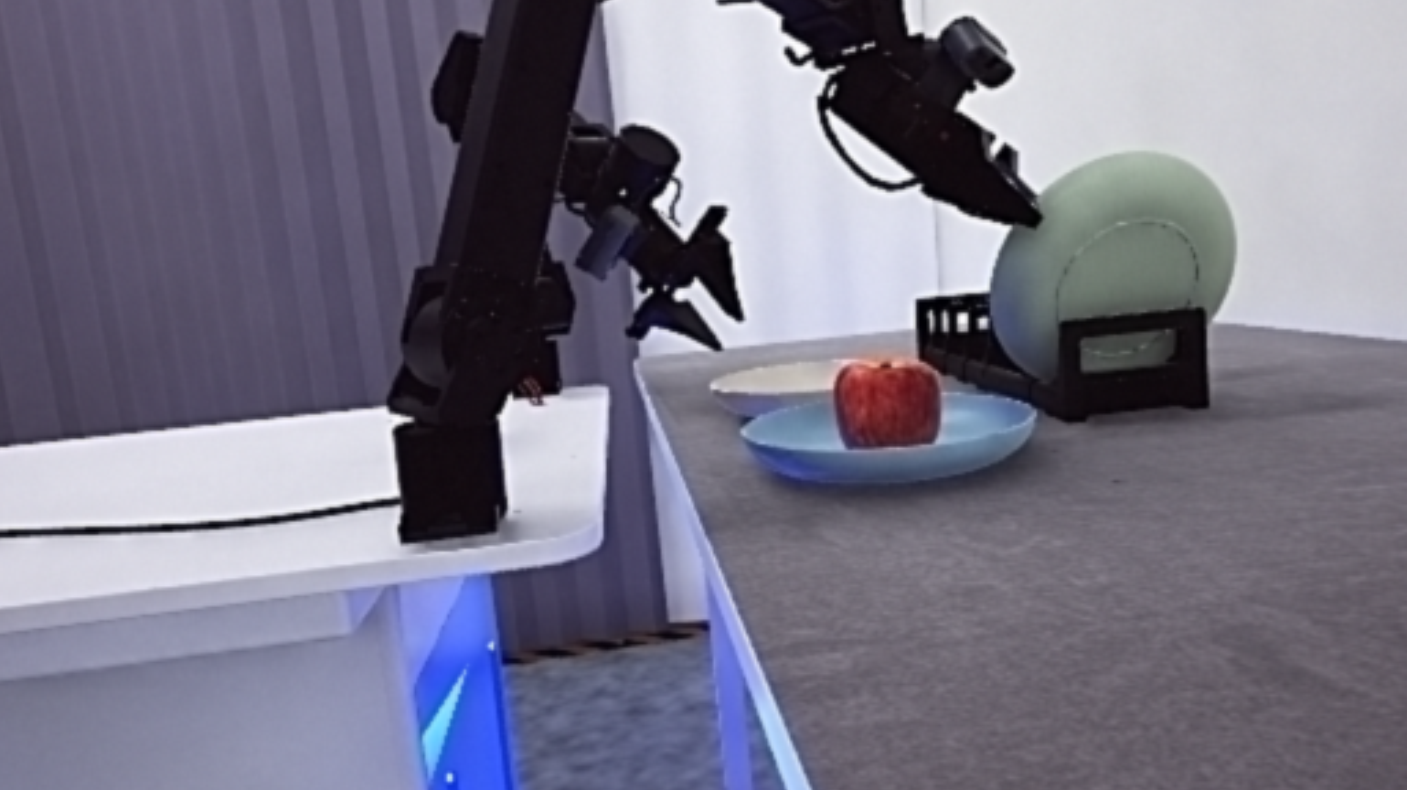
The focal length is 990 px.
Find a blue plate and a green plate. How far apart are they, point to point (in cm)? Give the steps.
Blue plate: pixel (991, 421), depth ≈ 71.3 cm
Green plate: pixel (1114, 234), depth ≈ 72.1 cm
Offset in the image plane ≈ 16.4 cm
Depth offset = 72.1 - 71.3 = 0.8 cm
Straight-line distance = sqrt(offset in the image plane^2 + depth offset^2) = sqrt(16.4^2 + 0.8^2) = 16.4 cm
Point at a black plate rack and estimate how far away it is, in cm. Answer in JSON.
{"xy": [1150, 388], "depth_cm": 74.8}
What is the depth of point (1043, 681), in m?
0.334
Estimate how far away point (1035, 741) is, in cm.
29.6
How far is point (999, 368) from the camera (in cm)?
89.5
